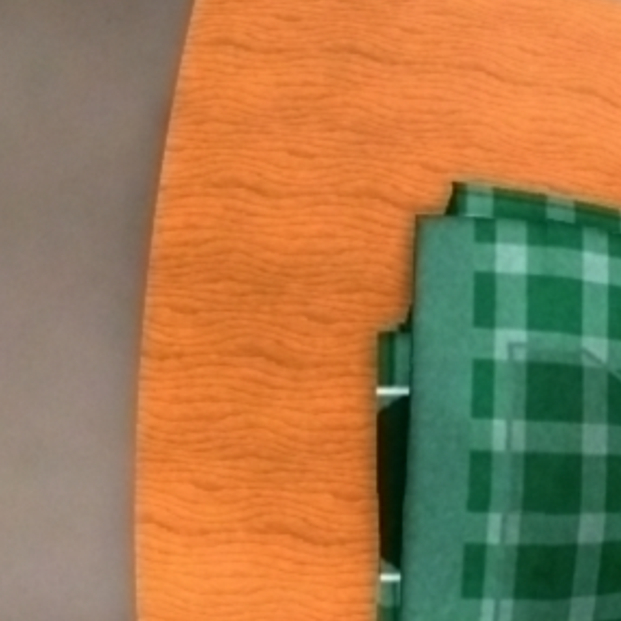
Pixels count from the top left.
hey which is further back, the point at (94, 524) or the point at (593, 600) point at (94, 524)
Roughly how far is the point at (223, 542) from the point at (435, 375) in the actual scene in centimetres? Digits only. 12.3
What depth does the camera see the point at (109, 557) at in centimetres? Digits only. 36.7
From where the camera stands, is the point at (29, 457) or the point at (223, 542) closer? point at (223, 542)
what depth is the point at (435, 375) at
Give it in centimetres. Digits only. 27.7
